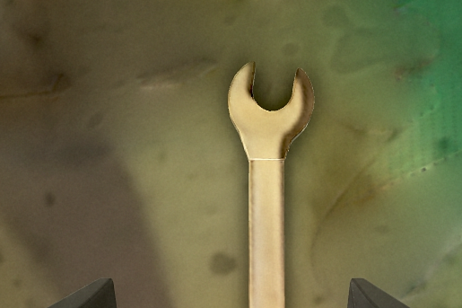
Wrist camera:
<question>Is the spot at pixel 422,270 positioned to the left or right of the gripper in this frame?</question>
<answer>Right.</answer>
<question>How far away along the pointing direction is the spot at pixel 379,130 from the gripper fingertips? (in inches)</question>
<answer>4.1in.</answer>
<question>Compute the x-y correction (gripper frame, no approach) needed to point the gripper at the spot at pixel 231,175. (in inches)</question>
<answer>Left 0.1in / down 0.5in.</answer>
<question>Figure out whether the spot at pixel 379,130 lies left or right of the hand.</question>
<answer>Right.</answer>
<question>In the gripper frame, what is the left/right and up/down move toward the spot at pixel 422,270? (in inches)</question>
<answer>Right 2.7in / down 1.7in.</answer>
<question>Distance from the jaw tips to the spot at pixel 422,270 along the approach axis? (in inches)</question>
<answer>3.0in.</answer>
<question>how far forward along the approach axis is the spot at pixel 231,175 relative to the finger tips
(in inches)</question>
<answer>3.8in.</answer>
